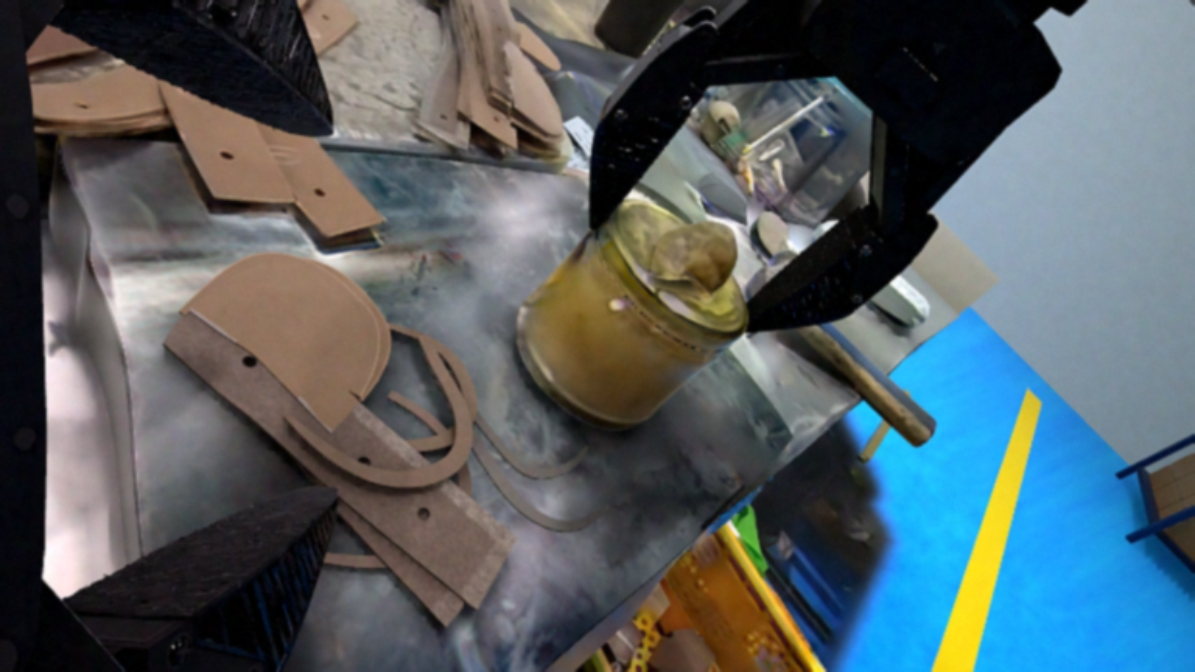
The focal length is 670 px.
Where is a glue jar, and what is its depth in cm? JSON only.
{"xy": [615, 344], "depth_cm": 28.7}
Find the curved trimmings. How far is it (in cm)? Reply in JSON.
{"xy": [458, 397], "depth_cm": 27.1}
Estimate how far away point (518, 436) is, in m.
0.293
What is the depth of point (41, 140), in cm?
26.1
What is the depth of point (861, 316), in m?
0.719
